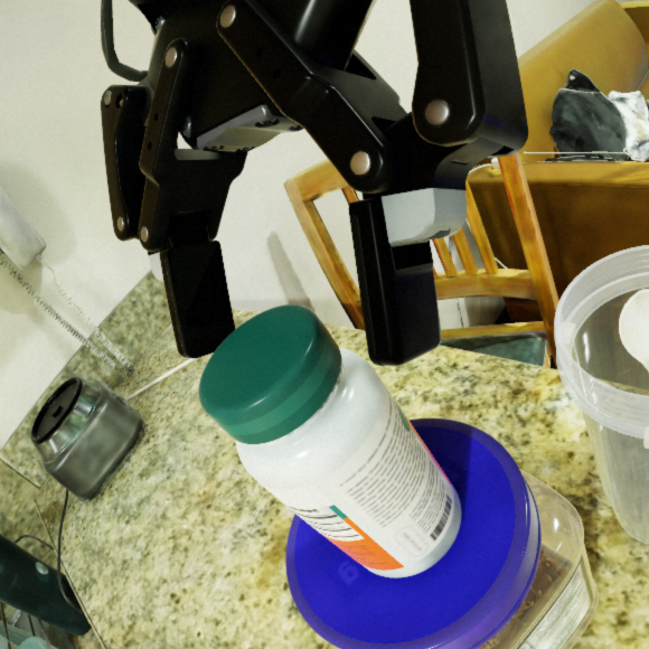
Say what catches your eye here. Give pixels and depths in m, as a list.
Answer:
- bottle (368, 478): 0.135 m

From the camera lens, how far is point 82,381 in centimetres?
69.6

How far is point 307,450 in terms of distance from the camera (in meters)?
0.128

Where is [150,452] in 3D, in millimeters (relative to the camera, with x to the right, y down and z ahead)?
(-252, 174, 667)

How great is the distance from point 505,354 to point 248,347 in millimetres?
853

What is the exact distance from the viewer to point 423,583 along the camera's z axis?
16.7 centimetres

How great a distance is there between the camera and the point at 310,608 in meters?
0.183

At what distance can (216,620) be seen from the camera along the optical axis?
405 millimetres

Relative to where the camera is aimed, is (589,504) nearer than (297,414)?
No

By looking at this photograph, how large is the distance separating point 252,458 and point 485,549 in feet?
0.314

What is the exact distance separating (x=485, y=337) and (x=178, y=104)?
93.1cm

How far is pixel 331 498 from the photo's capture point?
13.5cm

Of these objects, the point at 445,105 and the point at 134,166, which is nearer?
the point at 445,105

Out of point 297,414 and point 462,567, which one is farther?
point 462,567

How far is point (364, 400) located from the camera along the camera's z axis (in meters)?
0.134

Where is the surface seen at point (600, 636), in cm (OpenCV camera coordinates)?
(17.2, 19.7, 23.7)

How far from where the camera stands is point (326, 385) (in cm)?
12.7

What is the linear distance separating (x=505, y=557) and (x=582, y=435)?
0.242 meters
